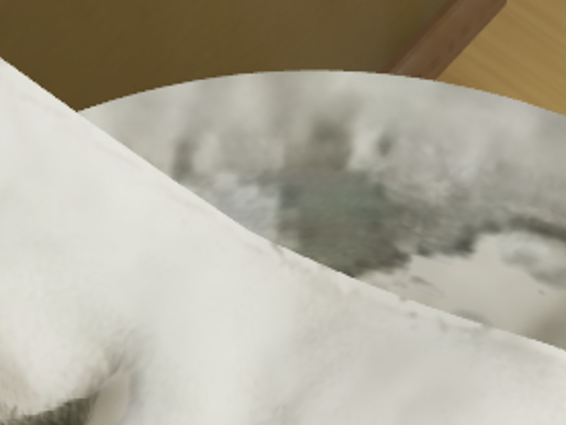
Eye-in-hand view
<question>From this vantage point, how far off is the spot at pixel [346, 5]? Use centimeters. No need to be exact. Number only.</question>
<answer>103</answer>
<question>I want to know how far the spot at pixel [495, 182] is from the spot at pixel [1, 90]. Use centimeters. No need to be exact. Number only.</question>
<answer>11</answer>
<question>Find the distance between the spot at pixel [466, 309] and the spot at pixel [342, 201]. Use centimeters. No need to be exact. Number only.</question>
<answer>5</answer>
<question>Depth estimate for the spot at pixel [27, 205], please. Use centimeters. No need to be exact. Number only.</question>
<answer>18</answer>
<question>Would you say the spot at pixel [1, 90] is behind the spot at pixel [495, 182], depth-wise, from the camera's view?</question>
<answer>No</answer>
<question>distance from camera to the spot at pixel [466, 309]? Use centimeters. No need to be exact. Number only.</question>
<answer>29</answer>
